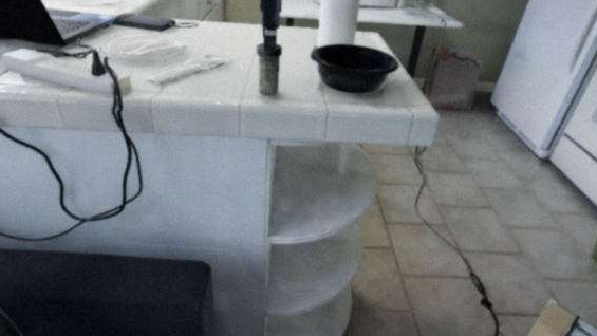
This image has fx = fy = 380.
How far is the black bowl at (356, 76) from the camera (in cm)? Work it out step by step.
True span ~ 13.9 cm
Edge pixels: (317, 64), (389, 73)
Apparent span = sqrt((389 - 317)**2 + (73 - 64)**2) = 73 px
Distance from the camera = focal length * true span / apparent span = 380 * 13.9 / 73 = 72.4 cm
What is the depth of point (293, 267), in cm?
109.2
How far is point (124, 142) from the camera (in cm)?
70.4
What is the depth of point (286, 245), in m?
1.164
